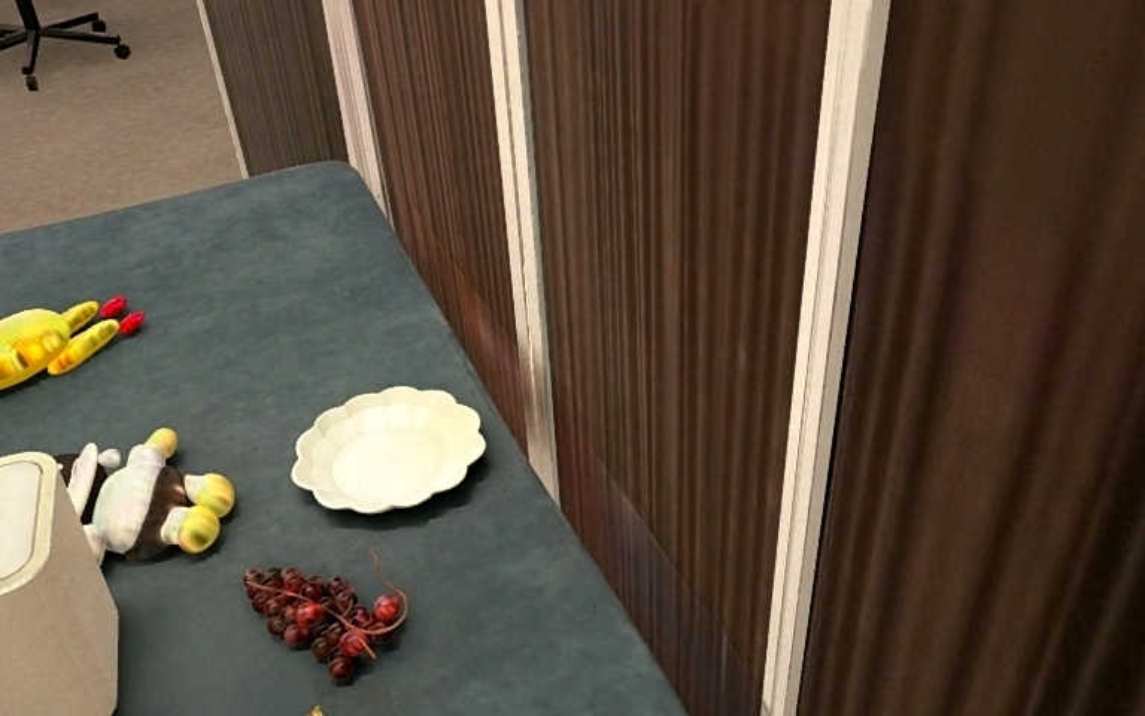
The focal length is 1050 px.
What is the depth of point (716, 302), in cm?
79.8
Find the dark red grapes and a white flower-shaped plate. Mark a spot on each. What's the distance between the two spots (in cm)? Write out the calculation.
Dark red grapes: at (348, 634), depth ~ 77.4 cm
White flower-shaped plate: at (379, 461), depth ~ 97.0 cm
Offset across the image ~ 10.9 cm
Depth offset = 97.0 - 77.4 = 19.6 cm
Straight-line distance = sqrt(offset across the image**2 + depth offset**2) = sqrt(10.9**2 + 19.6**2) = 22.4 cm
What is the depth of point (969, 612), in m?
0.583
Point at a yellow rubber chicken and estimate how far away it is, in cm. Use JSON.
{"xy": [33, 336], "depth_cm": 108.4}
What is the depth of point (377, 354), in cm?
111.3
